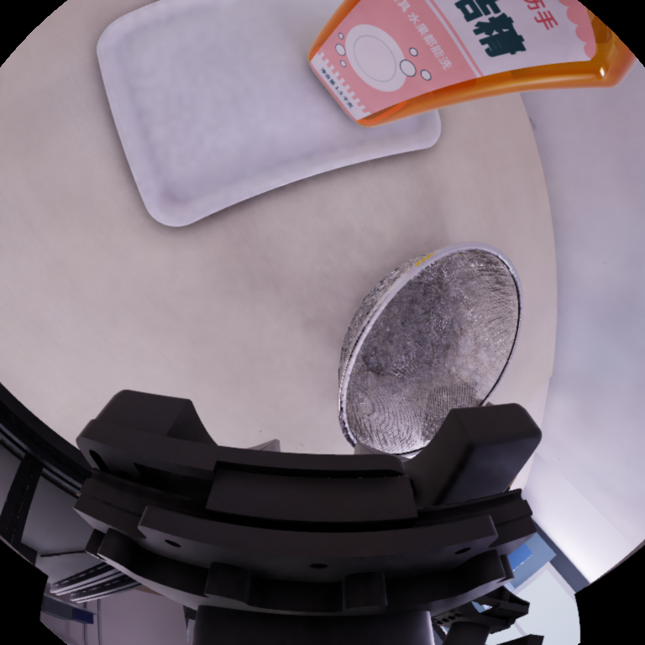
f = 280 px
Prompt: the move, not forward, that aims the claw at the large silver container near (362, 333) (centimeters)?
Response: 2.7 centimetres right, 4.8 centimetres up

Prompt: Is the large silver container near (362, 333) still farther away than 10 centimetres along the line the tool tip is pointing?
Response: no

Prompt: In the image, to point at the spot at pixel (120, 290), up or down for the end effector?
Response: up

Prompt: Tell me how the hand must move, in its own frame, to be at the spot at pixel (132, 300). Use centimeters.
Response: 14.9 centimetres left, 6.5 centimetres up, 7.0 centimetres forward

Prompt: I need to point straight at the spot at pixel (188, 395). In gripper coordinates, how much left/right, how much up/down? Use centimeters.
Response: 12.3 centimetres left, 3.4 centimetres down

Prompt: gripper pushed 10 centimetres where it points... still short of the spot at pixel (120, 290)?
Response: no

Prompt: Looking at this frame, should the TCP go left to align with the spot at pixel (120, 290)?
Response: yes

